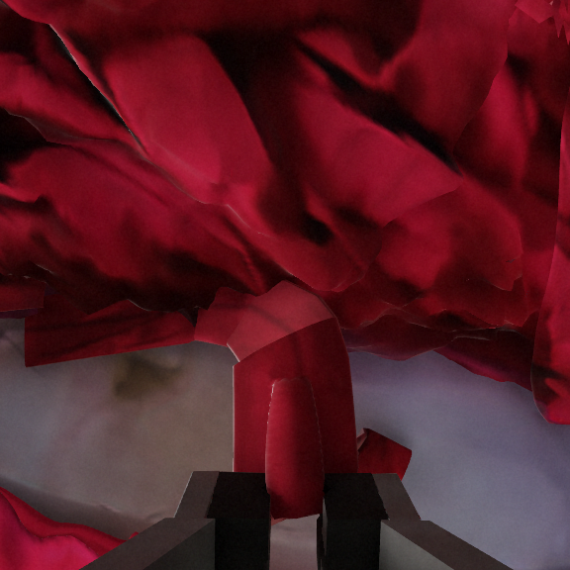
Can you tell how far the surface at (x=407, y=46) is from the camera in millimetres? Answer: 113
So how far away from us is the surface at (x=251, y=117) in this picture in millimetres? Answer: 108
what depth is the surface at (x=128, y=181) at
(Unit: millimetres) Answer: 133
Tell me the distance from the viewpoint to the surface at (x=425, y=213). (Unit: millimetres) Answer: 120
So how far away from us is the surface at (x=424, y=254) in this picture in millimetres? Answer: 123
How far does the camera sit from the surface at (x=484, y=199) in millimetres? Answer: 125
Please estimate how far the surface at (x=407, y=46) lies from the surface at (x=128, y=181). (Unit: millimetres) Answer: 84
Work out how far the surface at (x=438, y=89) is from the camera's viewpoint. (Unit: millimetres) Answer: 113
